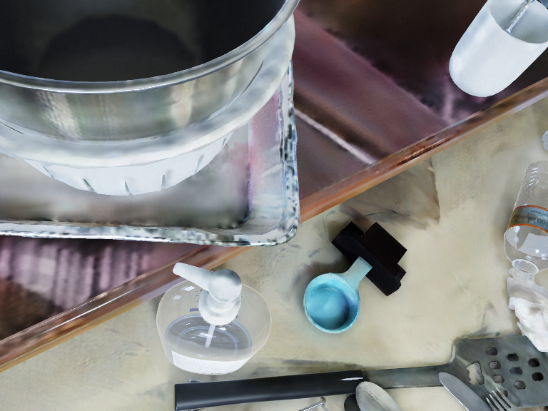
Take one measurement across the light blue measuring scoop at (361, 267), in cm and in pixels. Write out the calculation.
Real span ≈ 15.4 cm
Edge pixels: (311, 323), (391, 235)
Span in pixels = sqrt((391 - 311)^2 + (323 - 235)^2) = 119 px
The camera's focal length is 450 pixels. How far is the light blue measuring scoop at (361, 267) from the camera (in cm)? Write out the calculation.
Distance = focal length * real span / span in pixels = 450 * 15.4 / 119 = 58.2 cm
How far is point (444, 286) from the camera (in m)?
0.623
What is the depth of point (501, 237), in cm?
67.4
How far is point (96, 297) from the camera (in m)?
0.384
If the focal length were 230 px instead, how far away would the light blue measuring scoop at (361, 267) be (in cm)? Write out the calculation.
Distance = focal length * real span / span in pixels = 230 * 15.4 / 119 = 29.8 cm
